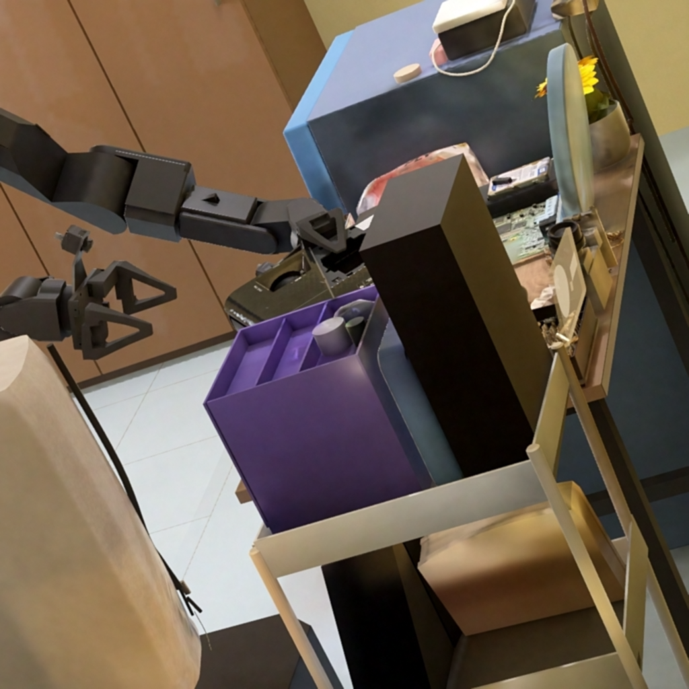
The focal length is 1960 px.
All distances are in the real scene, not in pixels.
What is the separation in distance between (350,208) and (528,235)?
0.448m

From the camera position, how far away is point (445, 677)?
2.266 meters

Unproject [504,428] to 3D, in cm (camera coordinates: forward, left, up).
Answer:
(205.1, -16.8, -8.8)

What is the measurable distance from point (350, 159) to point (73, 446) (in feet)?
3.603

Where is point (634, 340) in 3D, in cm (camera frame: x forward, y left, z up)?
(318.8, -47.1, 0.6)

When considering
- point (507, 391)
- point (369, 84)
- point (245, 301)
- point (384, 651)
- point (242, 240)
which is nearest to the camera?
point (507, 391)

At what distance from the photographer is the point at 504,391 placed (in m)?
2.031

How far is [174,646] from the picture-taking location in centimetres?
223.7

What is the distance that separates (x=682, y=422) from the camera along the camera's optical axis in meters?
3.241

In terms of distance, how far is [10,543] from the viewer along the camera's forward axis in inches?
85.38

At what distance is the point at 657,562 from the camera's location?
2.446 meters

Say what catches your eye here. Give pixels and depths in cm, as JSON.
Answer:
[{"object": "tall black box", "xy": [422, 281], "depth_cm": 199.0}, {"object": "round blue clock", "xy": [566, 132], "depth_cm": 261.2}]

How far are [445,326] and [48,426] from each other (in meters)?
0.449

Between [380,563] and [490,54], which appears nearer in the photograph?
[380,563]

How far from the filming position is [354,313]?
217.4 cm

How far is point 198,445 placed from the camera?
4.641 meters

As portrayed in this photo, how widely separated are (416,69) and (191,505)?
1578 millimetres

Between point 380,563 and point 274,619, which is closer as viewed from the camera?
point 380,563
